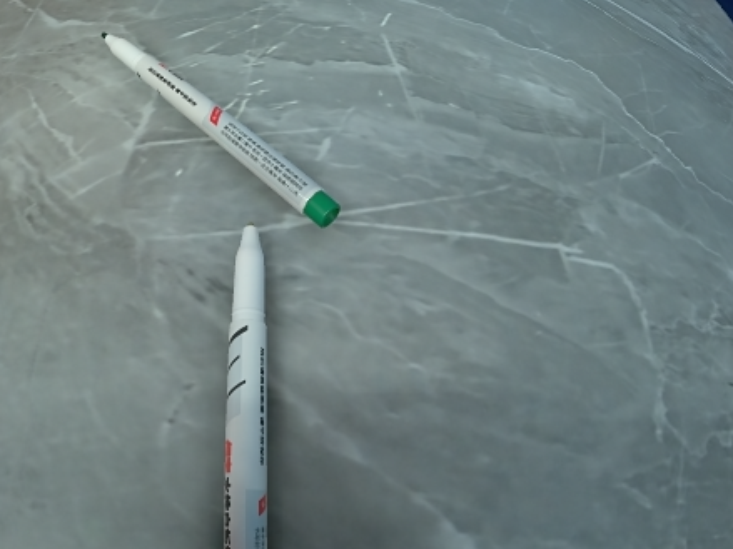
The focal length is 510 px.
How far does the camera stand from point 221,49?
7.28 inches

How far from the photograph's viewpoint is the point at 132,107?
166mm

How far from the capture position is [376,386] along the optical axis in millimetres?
135

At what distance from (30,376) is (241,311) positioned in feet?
0.216

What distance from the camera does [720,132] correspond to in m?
0.213

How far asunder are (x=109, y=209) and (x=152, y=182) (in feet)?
0.056

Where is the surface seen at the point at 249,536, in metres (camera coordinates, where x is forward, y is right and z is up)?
(0.104, -0.025, -0.061)

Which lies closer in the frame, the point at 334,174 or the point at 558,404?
the point at 558,404

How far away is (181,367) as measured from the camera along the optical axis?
12.9cm

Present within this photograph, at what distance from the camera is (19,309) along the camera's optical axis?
12.7 cm

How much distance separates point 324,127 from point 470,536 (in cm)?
13.7

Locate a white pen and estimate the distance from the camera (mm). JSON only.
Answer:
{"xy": [237, 494], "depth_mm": 108}

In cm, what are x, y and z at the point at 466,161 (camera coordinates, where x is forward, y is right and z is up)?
(17.4, 3.6, 3.9)

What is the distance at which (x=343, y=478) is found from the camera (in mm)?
123

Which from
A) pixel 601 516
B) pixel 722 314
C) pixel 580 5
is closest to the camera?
pixel 601 516

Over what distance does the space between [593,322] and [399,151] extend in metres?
0.087

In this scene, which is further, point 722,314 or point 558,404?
point 722,314

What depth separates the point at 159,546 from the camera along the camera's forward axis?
10.7 cm
